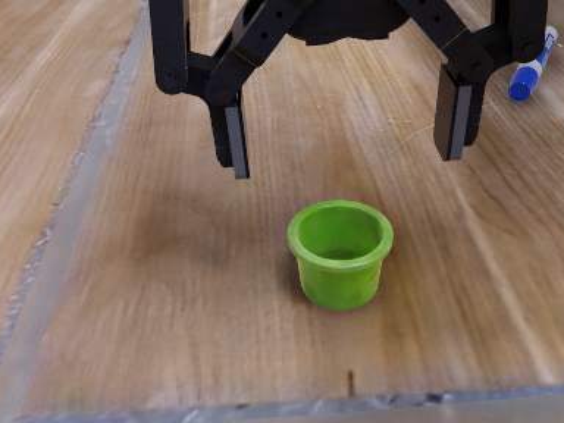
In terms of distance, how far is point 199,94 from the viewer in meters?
0.23

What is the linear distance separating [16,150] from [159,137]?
109mm

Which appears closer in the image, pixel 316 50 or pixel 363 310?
pixel 363 310

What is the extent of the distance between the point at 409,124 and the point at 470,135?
0.615 ft

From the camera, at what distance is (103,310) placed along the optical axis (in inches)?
11.64

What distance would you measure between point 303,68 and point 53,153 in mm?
231

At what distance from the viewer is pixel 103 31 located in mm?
631

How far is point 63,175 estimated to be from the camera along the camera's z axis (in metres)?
0.40

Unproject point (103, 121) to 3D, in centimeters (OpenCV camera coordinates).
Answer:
(-14.5, -7.3, 46.2)

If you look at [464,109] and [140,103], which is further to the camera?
[140,103]

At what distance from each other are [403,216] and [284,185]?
8.1cm

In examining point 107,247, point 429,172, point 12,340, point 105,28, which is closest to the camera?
point 12,340

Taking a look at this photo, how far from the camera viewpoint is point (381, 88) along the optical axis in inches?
18.90

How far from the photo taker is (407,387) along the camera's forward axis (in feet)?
0.82

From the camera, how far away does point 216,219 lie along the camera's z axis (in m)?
0.35

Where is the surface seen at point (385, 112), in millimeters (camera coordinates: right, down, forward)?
(81, -77, 447)

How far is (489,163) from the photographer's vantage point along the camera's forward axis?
38.3cm

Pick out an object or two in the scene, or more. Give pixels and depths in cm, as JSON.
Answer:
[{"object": "green cup", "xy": [337, 281], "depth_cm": 27.3}, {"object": "blue pen cap", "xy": [526, 85], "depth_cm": 43.6}]
